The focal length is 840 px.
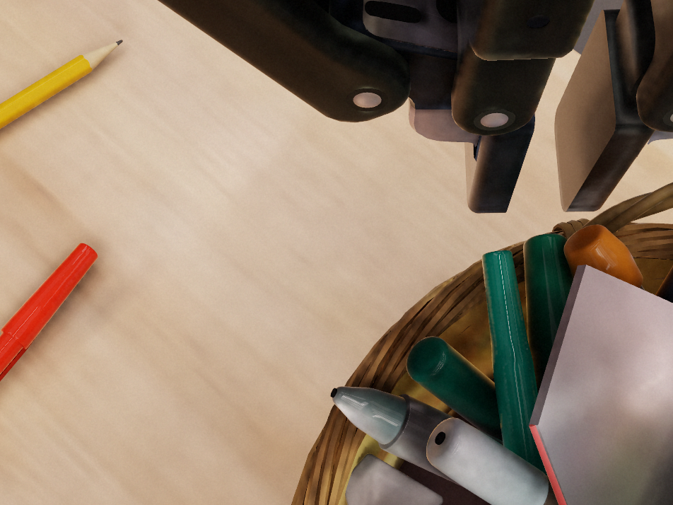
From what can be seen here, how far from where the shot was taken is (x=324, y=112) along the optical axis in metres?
0.12

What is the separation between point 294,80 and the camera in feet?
0.36

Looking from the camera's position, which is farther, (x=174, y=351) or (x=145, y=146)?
(x=145, y=146)

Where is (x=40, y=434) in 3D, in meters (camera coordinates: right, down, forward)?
(-0.094, 0.058, 0.269)

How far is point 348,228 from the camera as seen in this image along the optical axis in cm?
31.5

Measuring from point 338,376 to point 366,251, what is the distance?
0.05 metres

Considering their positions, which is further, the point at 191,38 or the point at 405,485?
the point at 191,38

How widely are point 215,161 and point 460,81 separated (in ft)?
0.72

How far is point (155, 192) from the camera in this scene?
0.31m

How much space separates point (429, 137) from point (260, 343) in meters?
0.17

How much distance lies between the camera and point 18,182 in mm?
309

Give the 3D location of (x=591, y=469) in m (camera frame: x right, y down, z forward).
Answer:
(0.040, 0.034, 0.134)

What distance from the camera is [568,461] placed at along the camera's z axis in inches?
5.17

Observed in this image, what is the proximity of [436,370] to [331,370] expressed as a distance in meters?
0.14

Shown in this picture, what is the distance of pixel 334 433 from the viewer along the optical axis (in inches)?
6.18

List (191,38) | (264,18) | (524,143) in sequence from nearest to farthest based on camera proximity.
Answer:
(264,18) → (524,143) → (191,38)

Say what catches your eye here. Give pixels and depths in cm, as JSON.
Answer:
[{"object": "yellow pencil", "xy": [42, 91], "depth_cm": 32.0}]

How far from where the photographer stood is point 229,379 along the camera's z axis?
0.931ft
